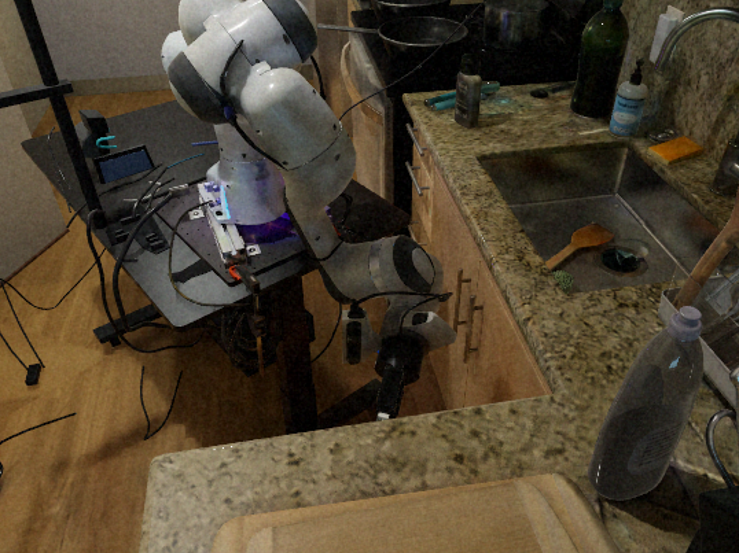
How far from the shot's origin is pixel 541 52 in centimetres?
194.3

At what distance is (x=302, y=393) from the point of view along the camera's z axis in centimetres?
162.6

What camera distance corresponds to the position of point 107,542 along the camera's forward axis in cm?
162.4

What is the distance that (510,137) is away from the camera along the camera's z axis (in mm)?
1513

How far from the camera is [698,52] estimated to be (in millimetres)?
1401

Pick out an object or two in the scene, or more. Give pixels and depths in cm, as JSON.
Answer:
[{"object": "frying pan", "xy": [410, 41], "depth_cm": 199.3}, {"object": "cabinet door", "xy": [504, 379], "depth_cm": 123.6}]

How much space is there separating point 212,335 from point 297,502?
138.6cm

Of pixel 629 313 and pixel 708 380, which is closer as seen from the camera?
pixel 708 380

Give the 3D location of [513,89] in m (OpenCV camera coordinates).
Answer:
(0.408, -0.531, 1.749)

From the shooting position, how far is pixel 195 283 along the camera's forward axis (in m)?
1.274

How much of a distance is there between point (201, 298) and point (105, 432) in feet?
3.001

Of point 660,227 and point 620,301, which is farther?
point 660,227

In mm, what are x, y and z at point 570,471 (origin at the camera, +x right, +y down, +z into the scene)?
(255, 246, 779)

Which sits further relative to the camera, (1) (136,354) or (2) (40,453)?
(1) (136,354)

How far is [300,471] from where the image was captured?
79.0 cm

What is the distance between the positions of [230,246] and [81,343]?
1191 millimetres

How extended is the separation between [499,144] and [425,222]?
0.397 meters

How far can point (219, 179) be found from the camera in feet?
4.302
